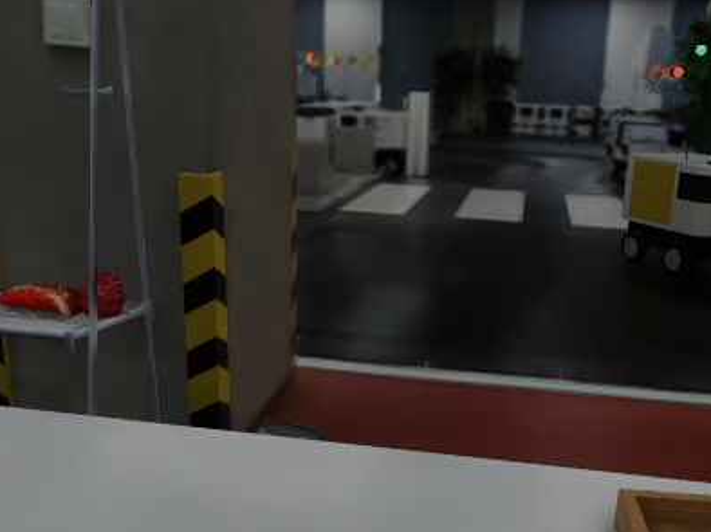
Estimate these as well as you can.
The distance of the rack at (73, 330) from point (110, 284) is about 16 cm.
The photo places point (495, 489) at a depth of 54 cm.
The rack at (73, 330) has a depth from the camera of 198 cm.
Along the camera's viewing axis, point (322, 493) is 53 cm out.
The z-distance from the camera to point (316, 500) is 52 cm.
